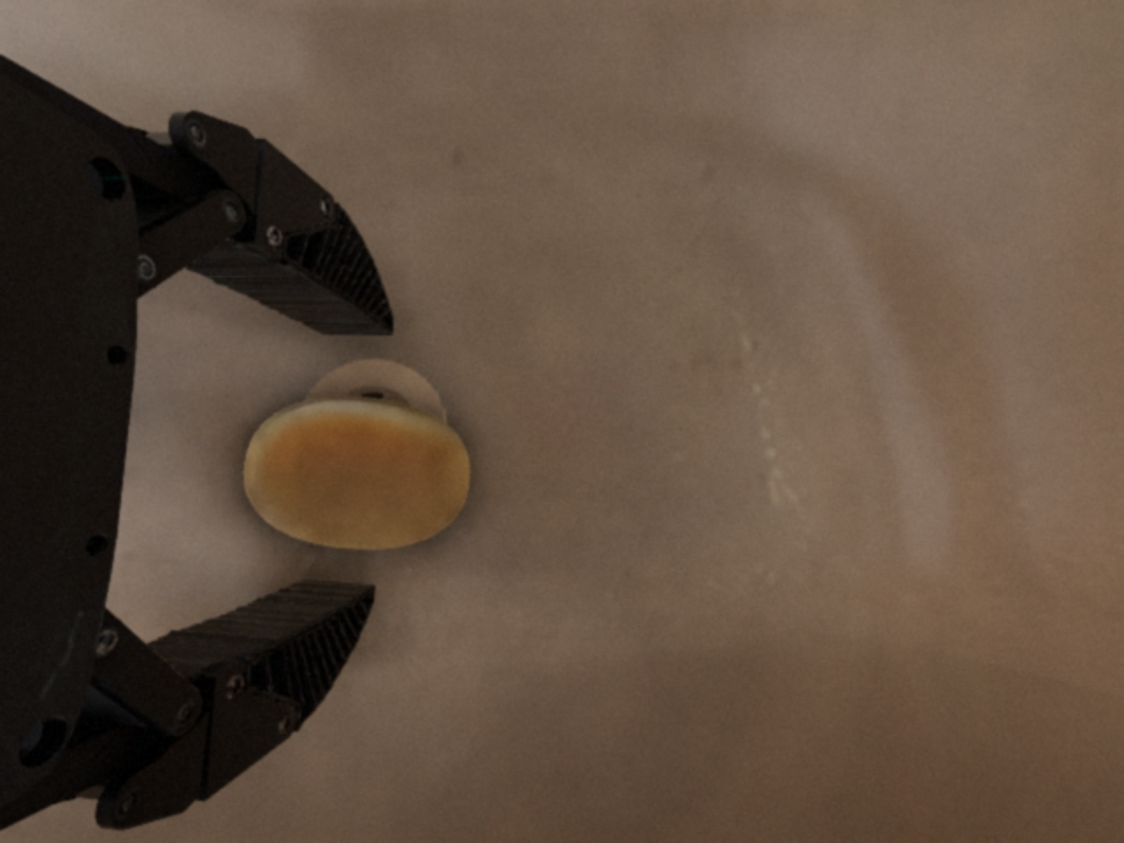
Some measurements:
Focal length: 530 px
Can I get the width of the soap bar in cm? 5.4 centimeters or so.
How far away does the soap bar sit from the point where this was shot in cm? 18.4 centimeters, roughly.
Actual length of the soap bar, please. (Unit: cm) close to 7.7 centimeters
